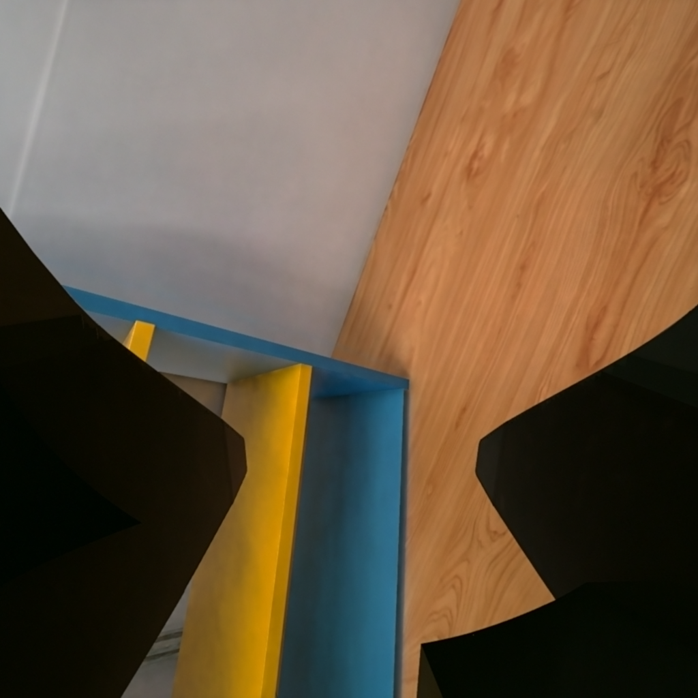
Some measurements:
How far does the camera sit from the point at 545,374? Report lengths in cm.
I'd estimate 28.2 cm.

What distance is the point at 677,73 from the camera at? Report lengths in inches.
Depth: 10.1 in.

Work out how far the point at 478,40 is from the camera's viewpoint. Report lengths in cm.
Approximately 44.1 cm.

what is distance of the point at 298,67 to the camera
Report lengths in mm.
Looks like 408 mm.

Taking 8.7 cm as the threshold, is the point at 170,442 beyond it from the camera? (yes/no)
no

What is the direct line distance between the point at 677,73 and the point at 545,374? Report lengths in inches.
9.6 in or so.

